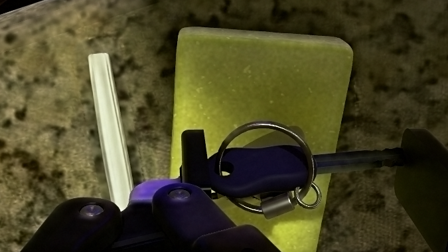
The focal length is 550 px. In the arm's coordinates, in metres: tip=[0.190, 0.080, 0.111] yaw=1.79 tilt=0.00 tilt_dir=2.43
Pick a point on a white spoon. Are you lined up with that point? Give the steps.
White spoon: pixel (115, 141)
Spot straight below the gripper: (273, 97)
Offset right in the image ≈ -0.066 m
Offset up in the image ≈ -0.025 m
Image right, in the arm's axes = (cos(yaw), sin(yaw)) = (cos(1.79), sin(1.79)) = (-0.217, 0.976)
Image up, in the arm's axes = (-sin(yaw), cos(yaw)) = (-0.976, -0.217)
Move = offset right × image right + offset up × image up = -0.066 × (-0.217, 0.976) + (-0.025) × (-0.976, -0.217) = (0.039, -0.059) m
New position = tip + move = (0.190, 0.080) + (0.039, -0.059) = (0.229, 0.021) m
Distance to move = √(0.039² + (-0.059)²) = 0.071 m
Lined up (within 0.02 m)? 0.071 ≥ 0.02, so no
